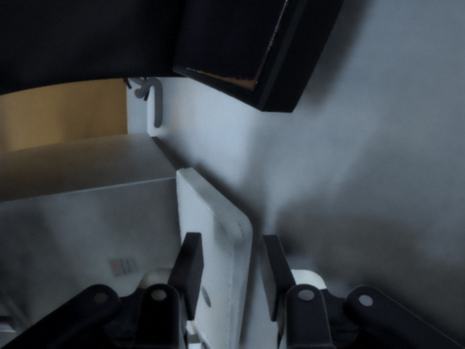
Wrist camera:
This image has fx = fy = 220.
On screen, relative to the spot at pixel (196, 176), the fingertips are lower.
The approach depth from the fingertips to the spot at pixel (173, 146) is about 7in.
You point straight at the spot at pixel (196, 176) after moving 1in left and 1in up.
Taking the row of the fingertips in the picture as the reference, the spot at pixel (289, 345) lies below it.
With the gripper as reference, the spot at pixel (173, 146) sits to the left.
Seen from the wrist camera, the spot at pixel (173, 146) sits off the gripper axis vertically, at 1in up.
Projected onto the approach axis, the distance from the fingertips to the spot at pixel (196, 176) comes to 3in.
